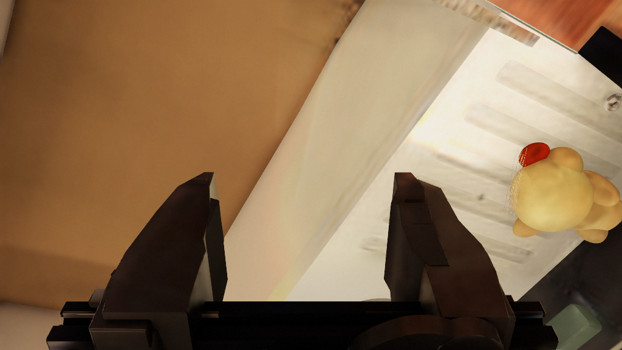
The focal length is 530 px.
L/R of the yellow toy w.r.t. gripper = right
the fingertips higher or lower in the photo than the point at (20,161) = lower
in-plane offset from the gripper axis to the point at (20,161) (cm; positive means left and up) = (15, -6)
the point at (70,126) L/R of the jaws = left
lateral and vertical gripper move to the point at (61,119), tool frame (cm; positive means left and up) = (13, -4)
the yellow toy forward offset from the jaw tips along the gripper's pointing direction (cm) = 5
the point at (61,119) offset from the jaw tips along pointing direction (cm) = 13
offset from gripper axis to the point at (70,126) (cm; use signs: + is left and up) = (12, -4)
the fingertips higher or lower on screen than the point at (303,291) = higher
